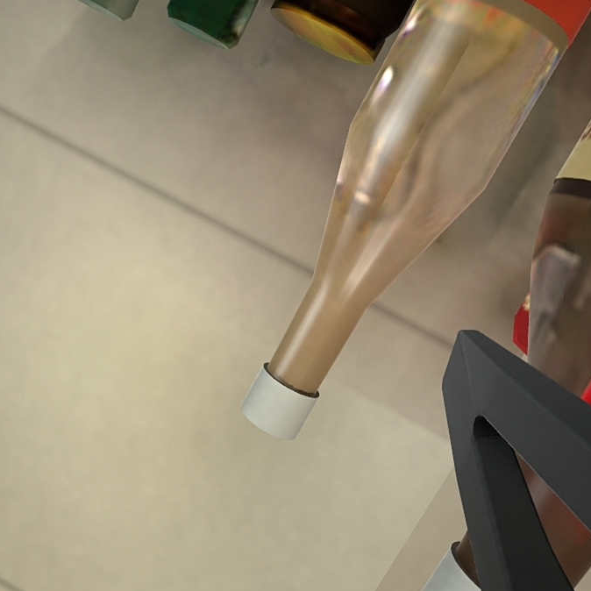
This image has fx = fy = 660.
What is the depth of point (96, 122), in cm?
42.1
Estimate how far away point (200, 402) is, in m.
0.43
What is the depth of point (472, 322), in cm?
40.0
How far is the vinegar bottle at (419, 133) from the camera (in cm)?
23.8
